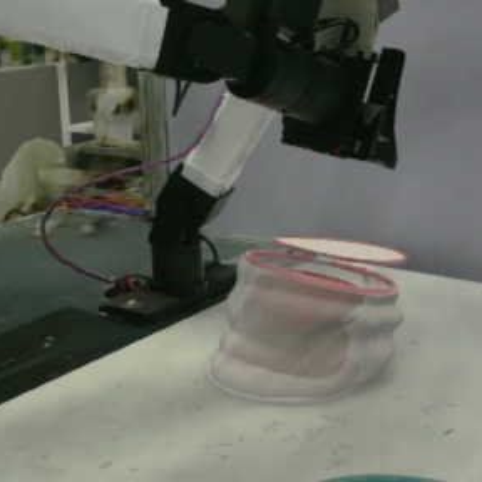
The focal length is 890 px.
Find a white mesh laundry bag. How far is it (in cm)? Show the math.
Position in the image: (271, 328)
Edge pixels: (226, 311), (392, 330)
Span in the image = sqrt((392 - 226)**2 + (330 - 311)**2) = 167 px
Physical span ~ 15.6 cm
Distance from the camera = focal length * physical span / span in the image = 890 * 15.6 / 167 = 83.1 cm
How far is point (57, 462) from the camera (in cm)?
71.4
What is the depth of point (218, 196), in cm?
101.6
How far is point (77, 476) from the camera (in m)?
0.692
